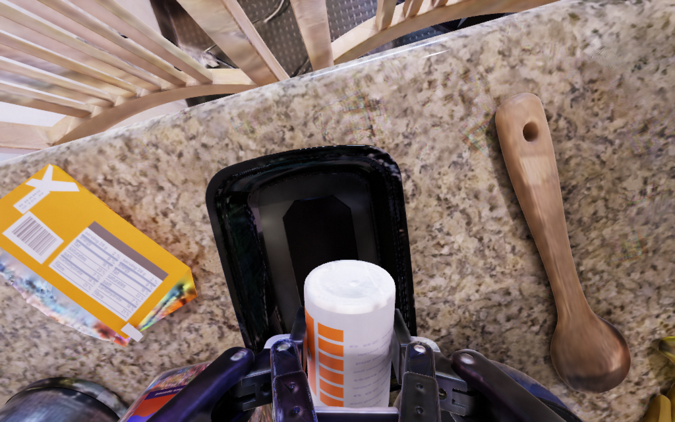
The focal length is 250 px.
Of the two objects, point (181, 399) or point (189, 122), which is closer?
point (181, 399)

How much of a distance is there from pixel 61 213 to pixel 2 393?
0.915ft

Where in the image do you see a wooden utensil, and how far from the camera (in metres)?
(602, 356), 0.243 metres

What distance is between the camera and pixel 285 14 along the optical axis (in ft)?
3.337

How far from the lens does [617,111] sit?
206mm

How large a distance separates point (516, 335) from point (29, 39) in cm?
59.5

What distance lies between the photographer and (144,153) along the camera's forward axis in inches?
8.82

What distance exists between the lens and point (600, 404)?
0.280 metres

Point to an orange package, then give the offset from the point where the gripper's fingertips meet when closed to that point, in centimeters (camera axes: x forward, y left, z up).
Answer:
(83, 254), offset (5.0, 21.8, 3.2)

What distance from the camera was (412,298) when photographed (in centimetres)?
20.4

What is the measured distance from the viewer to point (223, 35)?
0.262 meters

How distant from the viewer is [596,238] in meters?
0.233

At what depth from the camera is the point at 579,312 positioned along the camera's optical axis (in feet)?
0.779

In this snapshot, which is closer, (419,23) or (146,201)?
(146,201)

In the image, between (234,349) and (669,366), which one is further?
(669,366)

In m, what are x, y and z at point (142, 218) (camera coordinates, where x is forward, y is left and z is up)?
(0.239, 0.185, -0.007)

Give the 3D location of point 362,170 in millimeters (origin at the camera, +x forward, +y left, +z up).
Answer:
(213, -21, 34)

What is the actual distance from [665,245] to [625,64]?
17.0cm

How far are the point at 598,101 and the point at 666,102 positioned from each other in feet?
0.177

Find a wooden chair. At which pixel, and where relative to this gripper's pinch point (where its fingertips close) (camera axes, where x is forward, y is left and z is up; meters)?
[223, 31], offset (0.097, 0.123, 0.251)
